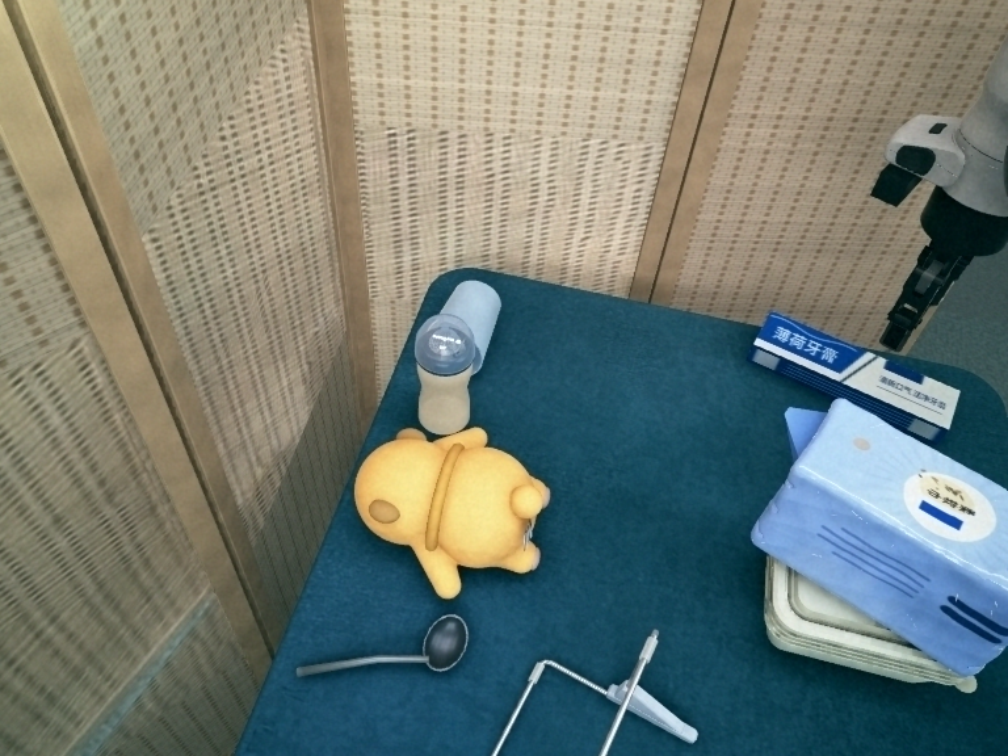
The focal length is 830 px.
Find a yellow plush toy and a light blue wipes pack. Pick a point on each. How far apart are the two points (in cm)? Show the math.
Yellow plush toy: pixel (487, 519), depth ≈ 72.6 cm
Light blue wipes pack: pixel (874, 517), depth ≈ 62.0 cm
Difference in the image plane ≈ 29.2 cm
Depth difference = 72.6 − 62.0 = 10.6 cm
Distance = √(difference in the image plane² + depth difference²) = √(29.2² + 10.6²) = 31.1 cm
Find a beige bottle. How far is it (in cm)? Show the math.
Position in the image: (445, 352)
Edges: (417, 374), (471, 374)
Apparent size = 471 − 417 = 54 px
Actual size ≈ 5.3 cm
Depth = focal length × actual size / apparent size = 830 × 5.3 / 54 = 81.5 cm
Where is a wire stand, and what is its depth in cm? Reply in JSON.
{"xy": [629, 694], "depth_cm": 57.0}
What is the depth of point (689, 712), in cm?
71.8
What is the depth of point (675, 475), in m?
0.873
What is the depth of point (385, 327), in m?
1.295
